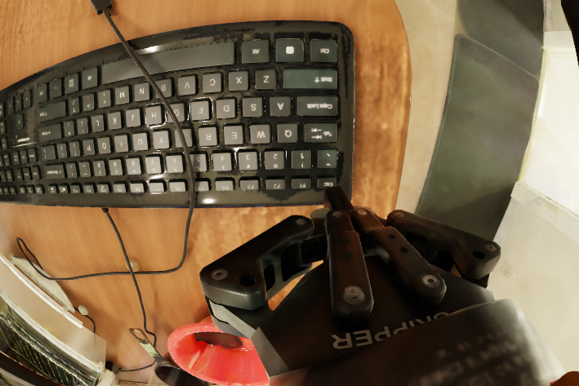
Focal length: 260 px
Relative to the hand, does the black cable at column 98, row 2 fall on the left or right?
Confirmed: left.
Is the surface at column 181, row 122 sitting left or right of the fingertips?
That's left.
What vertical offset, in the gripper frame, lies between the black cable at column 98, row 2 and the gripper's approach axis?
Jog 6.5 inches up.
